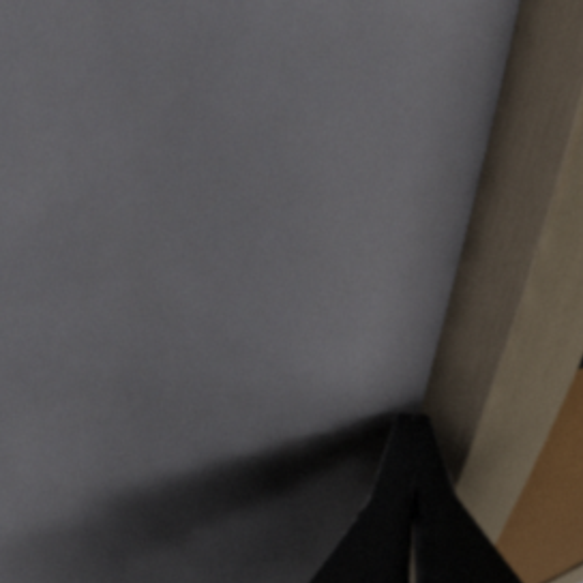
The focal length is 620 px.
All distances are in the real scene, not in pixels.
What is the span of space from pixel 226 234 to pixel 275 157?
0.044ft

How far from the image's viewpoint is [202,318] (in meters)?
0.096

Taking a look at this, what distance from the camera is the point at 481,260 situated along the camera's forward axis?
3.97 inches

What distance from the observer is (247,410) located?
112 mm

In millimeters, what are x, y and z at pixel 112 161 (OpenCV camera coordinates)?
(-24, -16, 77)

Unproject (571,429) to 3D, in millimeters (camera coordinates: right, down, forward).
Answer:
(62, 33, 128)

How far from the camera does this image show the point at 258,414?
113 mm

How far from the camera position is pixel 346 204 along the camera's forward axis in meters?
0.093

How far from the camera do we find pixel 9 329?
3.39 inches

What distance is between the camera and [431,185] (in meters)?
0.096

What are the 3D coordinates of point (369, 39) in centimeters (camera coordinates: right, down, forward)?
(1.0, -3.4, 7.8)

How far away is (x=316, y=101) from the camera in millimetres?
81

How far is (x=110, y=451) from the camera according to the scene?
0.349ft
